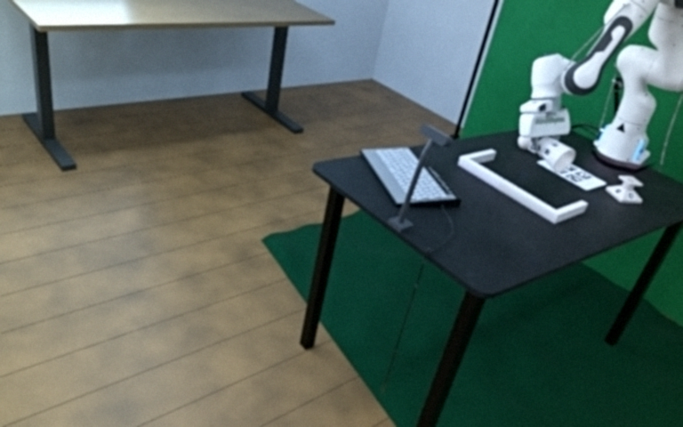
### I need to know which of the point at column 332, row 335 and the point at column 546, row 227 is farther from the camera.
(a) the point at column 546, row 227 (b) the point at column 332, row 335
b

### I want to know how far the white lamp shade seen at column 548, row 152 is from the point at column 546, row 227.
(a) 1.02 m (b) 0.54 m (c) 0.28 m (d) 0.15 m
c

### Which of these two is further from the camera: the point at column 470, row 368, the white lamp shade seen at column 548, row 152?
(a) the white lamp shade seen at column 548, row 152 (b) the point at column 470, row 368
b

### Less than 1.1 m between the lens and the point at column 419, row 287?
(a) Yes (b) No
b

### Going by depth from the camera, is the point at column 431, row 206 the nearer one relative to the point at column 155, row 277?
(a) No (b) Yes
b

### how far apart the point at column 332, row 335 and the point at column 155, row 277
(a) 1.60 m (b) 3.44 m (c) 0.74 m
c

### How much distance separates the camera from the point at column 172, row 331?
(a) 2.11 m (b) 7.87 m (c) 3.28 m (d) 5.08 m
a

